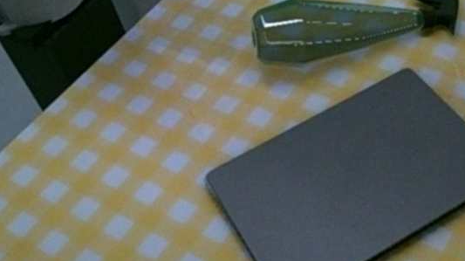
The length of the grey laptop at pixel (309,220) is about 30.5 centimeters.
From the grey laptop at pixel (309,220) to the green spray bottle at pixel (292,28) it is 25.7 centimeters.
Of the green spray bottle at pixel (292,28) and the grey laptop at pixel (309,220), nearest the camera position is the grey laptop.
